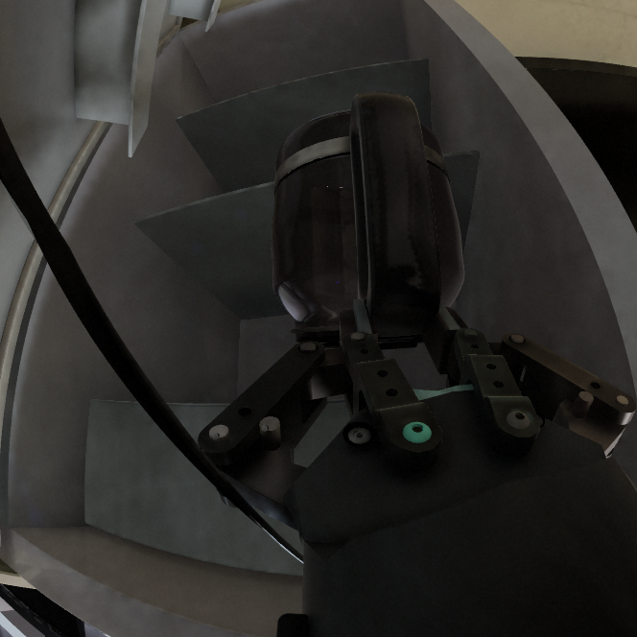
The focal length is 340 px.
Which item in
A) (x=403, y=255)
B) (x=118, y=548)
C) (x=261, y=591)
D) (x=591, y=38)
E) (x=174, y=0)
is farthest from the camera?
(x=591, y=38)

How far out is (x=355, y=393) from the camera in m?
0.107

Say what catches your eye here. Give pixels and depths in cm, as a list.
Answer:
- glass coffee pot (384, 168): 13.5 cm

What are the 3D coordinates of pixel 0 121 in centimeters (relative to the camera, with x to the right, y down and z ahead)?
(-3.5, -2.1, 2.2)

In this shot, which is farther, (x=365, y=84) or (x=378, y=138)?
(x=365, y=84)

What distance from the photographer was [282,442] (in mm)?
92

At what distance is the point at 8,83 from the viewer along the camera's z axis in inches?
4.71

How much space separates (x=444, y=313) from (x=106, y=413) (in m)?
0.300

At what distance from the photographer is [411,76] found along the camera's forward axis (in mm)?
395

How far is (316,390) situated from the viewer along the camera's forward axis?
0.121m

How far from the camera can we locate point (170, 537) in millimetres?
216

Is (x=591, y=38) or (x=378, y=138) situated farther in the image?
(x=591, y=38)

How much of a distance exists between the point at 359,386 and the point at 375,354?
1.9 cm

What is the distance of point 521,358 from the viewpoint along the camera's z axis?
110 mm

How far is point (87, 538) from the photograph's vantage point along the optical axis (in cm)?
20.5

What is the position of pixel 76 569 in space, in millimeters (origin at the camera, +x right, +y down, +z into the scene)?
(-154, 162, 139)

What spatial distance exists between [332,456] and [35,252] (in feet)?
1.033

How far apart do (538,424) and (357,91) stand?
1.661ft
